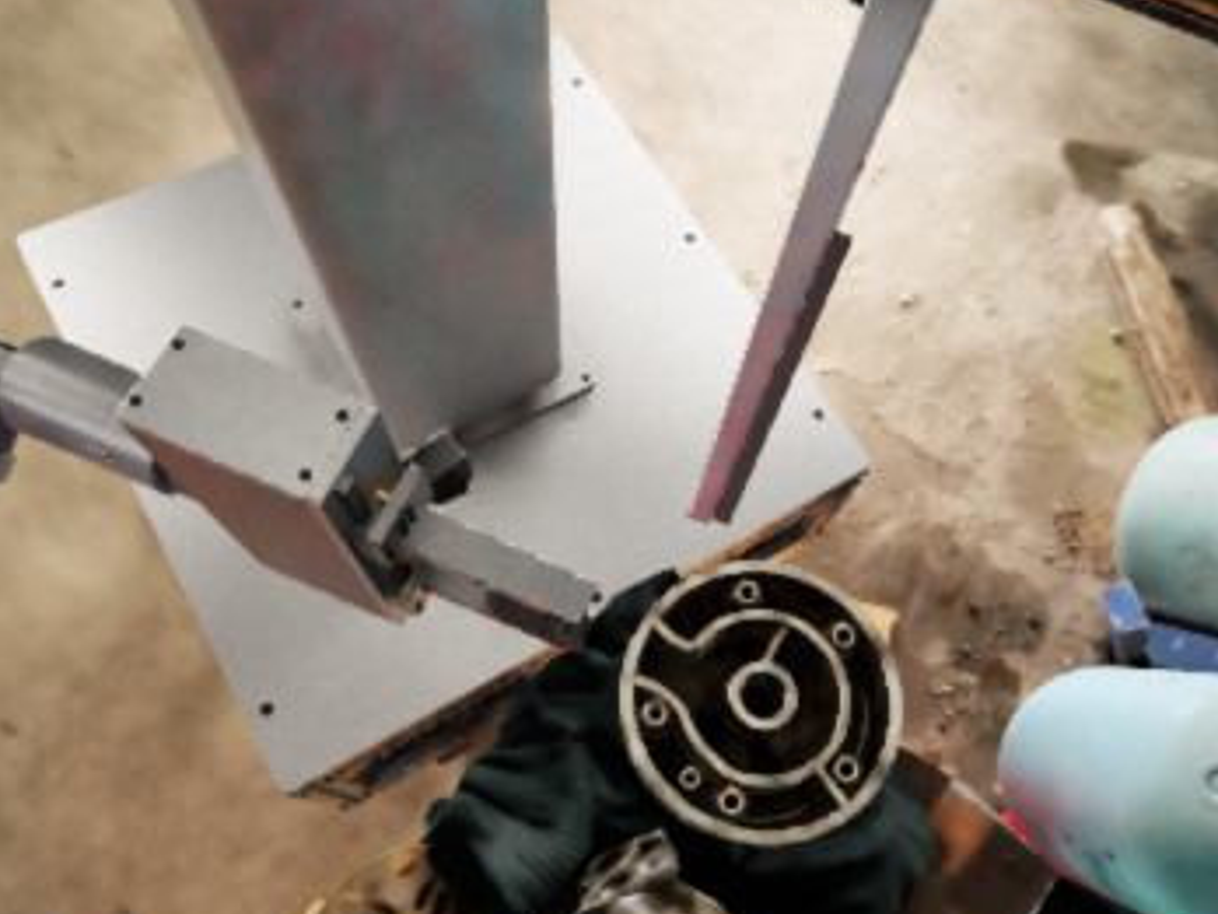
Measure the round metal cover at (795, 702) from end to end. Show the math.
Actual size ≈ 12.2 cm
Endpoints: (619, 702), (903, 702)
Apparent size = 903 - 619 = 284 px
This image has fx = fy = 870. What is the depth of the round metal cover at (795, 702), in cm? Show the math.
Depth = focal length · actual size / apparent size = 870 · 12.2 / 284 = 37.4 cm
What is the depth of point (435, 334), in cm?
56.3
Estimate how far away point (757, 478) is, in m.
0.702
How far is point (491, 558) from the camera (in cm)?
36.4
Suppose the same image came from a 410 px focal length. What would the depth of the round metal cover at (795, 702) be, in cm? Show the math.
Depth = focal length · actual size / apparent size = 410 · 12.2 / 284 = 17.6 cm
